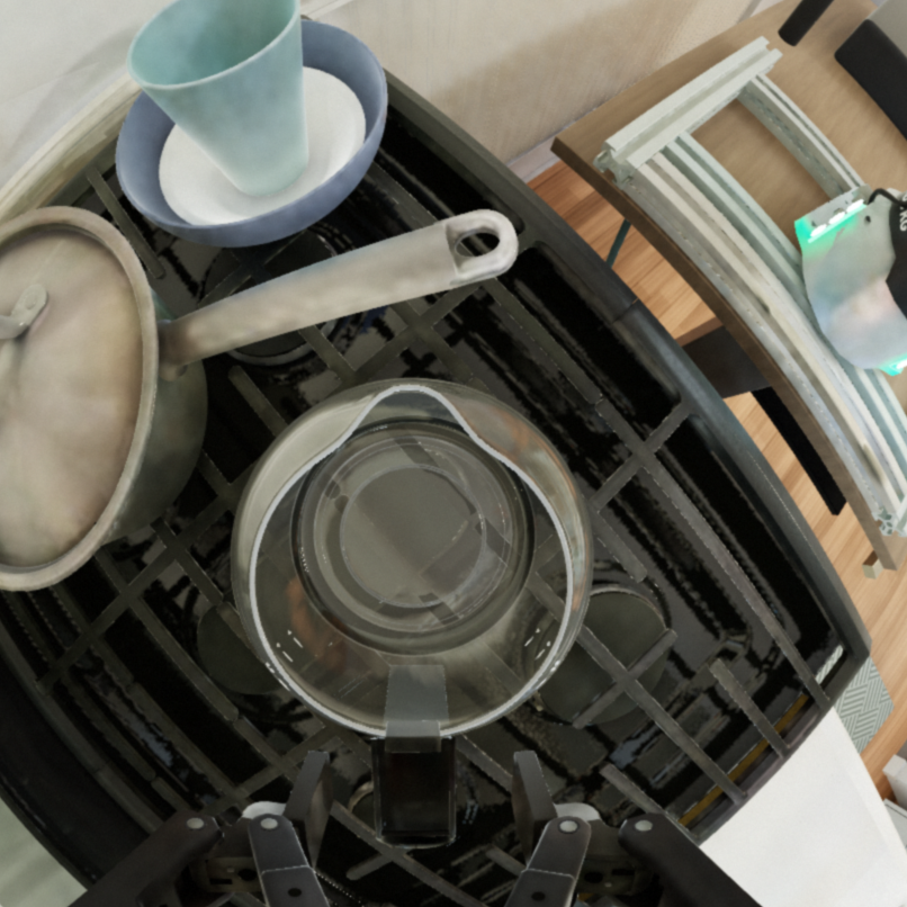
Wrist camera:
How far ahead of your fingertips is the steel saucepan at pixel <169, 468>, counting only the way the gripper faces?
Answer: Still 3.2 inches.
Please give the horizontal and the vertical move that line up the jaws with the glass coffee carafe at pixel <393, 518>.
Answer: It needs 0.7 inches to the left and 3.0 inches up.
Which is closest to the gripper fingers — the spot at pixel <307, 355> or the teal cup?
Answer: That's the spot at pixel <307, 355>.
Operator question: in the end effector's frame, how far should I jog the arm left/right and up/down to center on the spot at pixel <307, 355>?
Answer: In the end effector's frame, pointing the fingers straight at the spot at pixel <307, 355> calls for a shift of 3.3 inches to the left and 7.3 inches up.
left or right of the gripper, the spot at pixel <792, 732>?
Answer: Right, judging by the image.
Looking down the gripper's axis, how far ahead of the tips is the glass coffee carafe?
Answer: That'd be 5.1 inches.
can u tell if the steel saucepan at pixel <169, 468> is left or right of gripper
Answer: left
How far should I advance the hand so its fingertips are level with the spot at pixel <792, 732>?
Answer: Roughly 5.6 inches.
